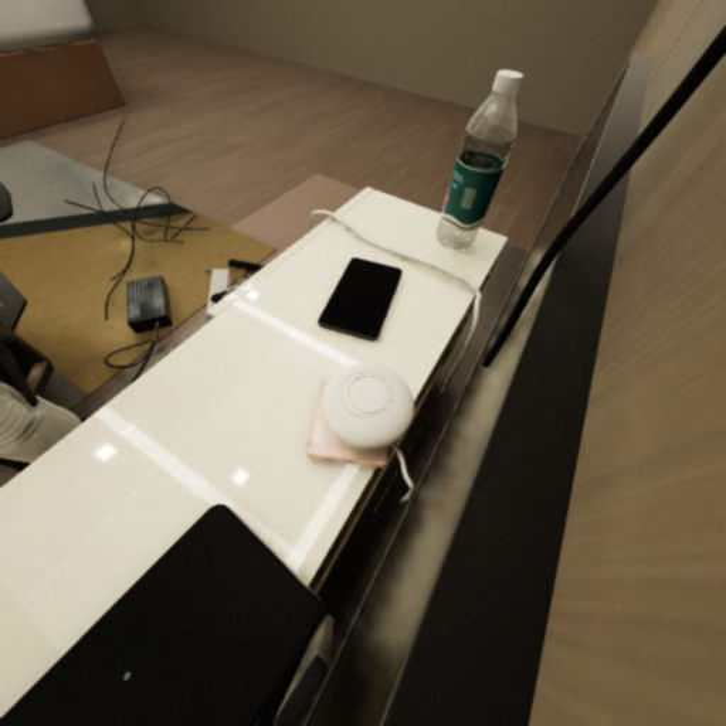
Input: In this picture, how far from the camera is the round white lamp seen at (373, 410) in cm?
Output: 28.1
Input: Distance of point (723, 209) from the lens in cm?
Output: 10.8
Input: distance from camera to the clear water bottle seen at (464, 209) in cm?
Output: 47.4
Input: Compare the black smartphone seen at (352, 298) with the white power strip seen at (219, 287): which one is closer to the camera?
Output: black smartphone
Input: Depth to point (196, 451), please. [cm]
Output: 31.6
Input: In this picture, how far from the camera is point (600, 343) in cm?
Output: 14.9
Input: How long would a straight line from the black smartphone seen at (352, 298) to the white power strip seen at (219, 287) be in cm?
Output: 74.8
Input: Point (616, 609) or point (207, 210): which one is nearer the camera?
Output: point (616, 609)
